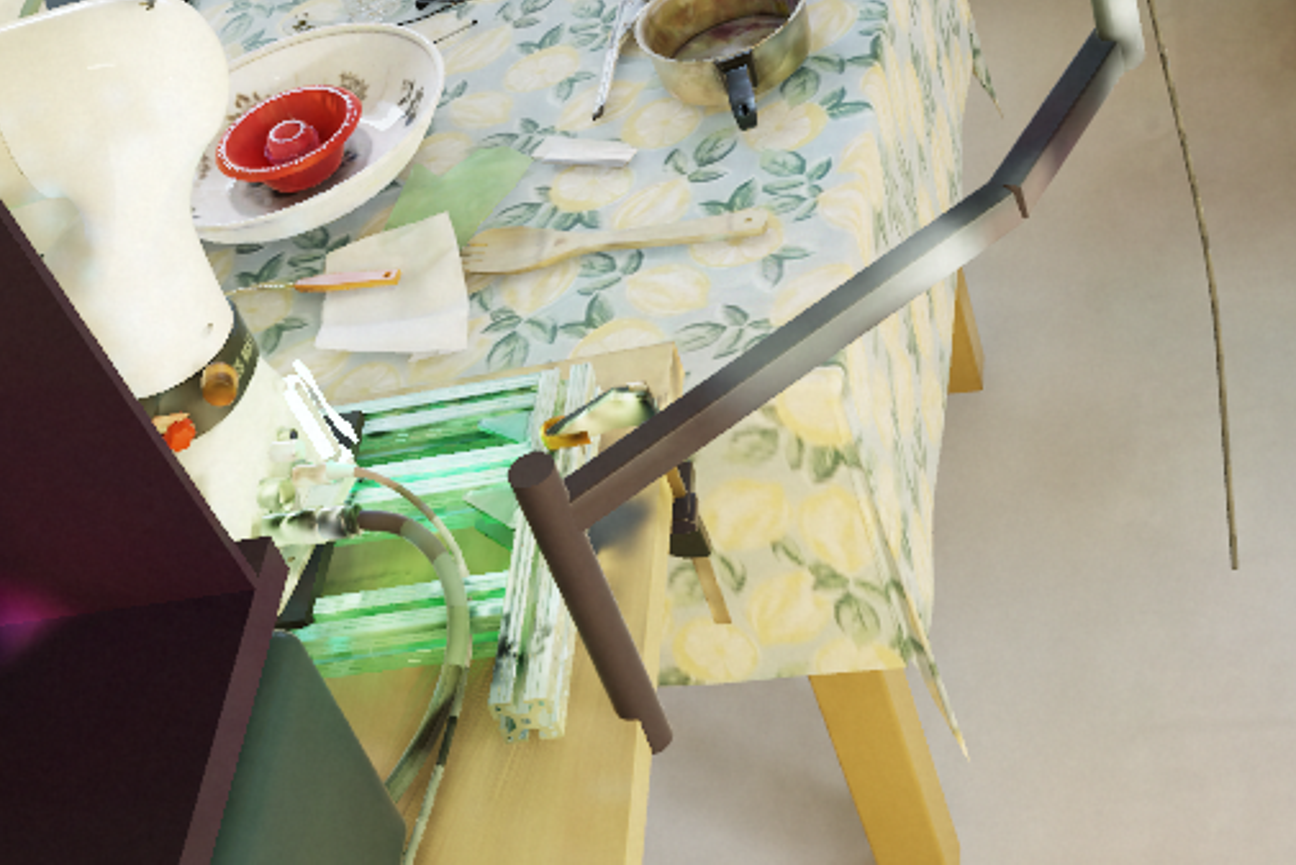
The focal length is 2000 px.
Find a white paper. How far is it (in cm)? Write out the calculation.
Position in the image: (414, 324)
Endpoints: (323, 310), (463, 279)
Apparent size = √((463 − 323)² + (310 − 279)²) = 143 px
True size ≈ 13.2 cm
Distance from the camera = focal length × true size / apparent size = 2000 × 13.2 / 143 = 184.6 cm
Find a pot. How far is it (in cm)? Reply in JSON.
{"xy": [740, 42], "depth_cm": 188.4}
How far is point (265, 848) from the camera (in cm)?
100.6
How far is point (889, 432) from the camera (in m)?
1.626
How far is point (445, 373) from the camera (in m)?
1.648
